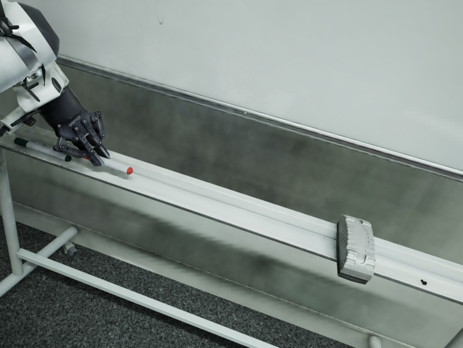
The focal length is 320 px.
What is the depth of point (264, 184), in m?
1.021
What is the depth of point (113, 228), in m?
1.292
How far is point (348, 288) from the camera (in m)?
1.122
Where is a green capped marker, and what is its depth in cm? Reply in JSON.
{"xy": [32, 145], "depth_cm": 74.3}
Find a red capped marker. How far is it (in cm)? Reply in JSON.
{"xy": [124, 170], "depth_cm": 69.3}
